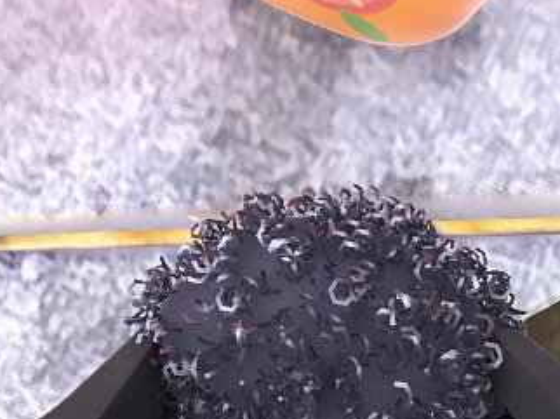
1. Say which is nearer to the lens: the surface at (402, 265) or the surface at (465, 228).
surface at (402, 265)
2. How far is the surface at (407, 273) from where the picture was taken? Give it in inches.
3.8
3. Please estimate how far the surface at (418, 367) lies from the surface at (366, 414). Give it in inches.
0.4
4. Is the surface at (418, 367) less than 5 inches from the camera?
yes
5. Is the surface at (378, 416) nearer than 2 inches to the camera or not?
no
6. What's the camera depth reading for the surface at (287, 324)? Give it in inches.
3.6
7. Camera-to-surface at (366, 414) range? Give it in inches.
3.6
